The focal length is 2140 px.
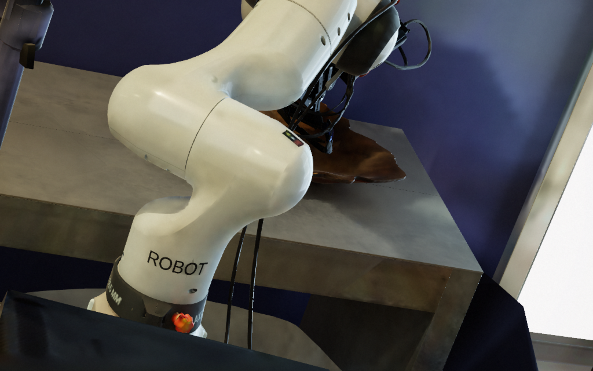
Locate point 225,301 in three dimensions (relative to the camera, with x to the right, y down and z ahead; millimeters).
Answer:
(-123, 202, 3726)

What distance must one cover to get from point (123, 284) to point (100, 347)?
23.1 centimetres

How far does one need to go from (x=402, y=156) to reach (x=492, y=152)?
0.889 ft

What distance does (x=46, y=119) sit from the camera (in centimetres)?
320.5

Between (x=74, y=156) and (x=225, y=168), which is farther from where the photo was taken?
(x=74, y=156)

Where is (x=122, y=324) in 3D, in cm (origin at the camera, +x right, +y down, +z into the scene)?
(-19.2, 15.3, 236.3)

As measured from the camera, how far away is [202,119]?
2.438m

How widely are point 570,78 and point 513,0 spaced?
0.652 ft

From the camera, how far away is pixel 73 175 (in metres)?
3.076

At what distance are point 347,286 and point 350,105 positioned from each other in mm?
494

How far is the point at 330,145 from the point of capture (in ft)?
10.811

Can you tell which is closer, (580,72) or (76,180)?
(76,180)

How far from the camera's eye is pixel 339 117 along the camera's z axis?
315.0 centimetres

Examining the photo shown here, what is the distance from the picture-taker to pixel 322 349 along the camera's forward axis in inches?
143.15

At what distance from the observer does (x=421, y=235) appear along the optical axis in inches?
128.69

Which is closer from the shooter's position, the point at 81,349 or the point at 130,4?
the point at 81,349

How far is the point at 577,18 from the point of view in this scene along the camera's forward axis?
3615 mm
